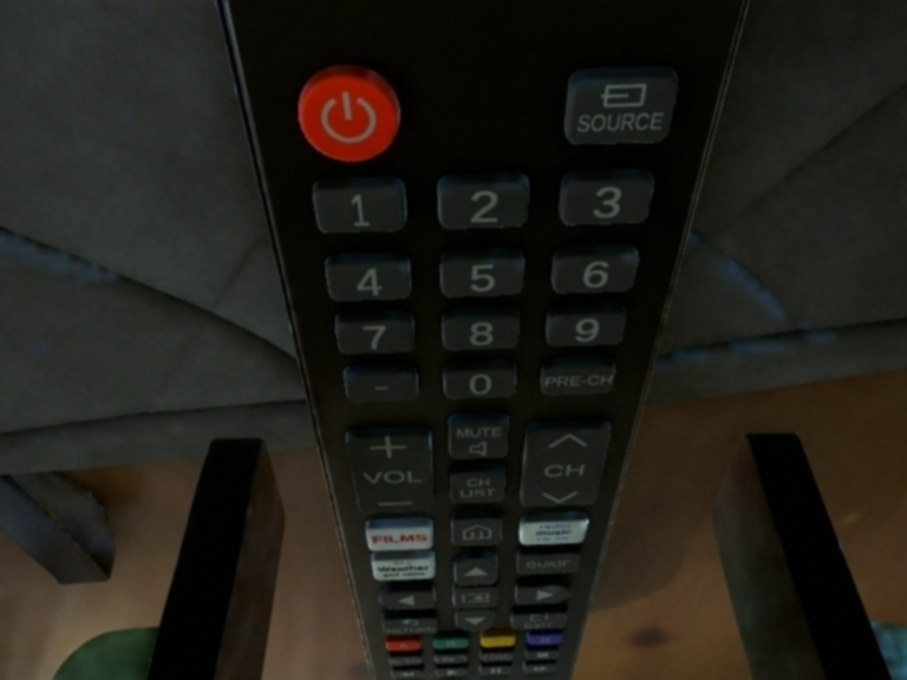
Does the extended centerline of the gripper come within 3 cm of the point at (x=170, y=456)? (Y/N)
N
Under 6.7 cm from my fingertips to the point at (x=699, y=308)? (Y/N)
Y
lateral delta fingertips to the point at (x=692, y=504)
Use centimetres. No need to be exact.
right: 4 cm
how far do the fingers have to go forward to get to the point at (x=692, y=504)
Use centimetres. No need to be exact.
2 cm
